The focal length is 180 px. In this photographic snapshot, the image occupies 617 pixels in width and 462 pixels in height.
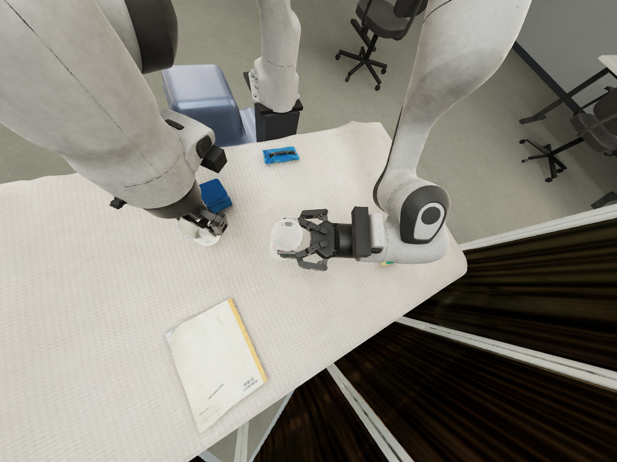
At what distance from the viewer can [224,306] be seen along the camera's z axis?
1.433 feet

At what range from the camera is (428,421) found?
497 mm

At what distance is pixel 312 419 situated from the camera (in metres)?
0.668

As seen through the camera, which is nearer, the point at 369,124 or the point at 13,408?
the point at 13,408

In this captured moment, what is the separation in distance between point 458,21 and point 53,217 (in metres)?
0.830

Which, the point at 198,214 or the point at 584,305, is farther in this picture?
the point at 584,305

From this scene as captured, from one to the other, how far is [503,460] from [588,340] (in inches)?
14.27

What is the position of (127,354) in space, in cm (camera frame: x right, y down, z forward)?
(-37.8, 25.7, 37.9)

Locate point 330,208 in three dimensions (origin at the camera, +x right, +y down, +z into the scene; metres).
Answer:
(0.073, -0.075, 0.600)

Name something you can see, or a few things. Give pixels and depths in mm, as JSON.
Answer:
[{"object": "white notebook", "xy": [213, 343], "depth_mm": 409}, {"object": "blue packet", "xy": [267, 155], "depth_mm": 584}, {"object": "clear plastic bottle", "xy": [291, 236], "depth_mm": 328}]

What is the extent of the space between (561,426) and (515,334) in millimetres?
230

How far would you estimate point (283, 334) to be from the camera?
45.2 cm

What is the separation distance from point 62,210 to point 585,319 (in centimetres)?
133.9

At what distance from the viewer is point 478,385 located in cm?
53.2

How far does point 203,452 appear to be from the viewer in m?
0.676

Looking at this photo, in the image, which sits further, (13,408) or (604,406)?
(604,406)

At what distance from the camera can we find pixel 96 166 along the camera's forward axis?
14.4cm

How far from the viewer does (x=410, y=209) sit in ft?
1.025
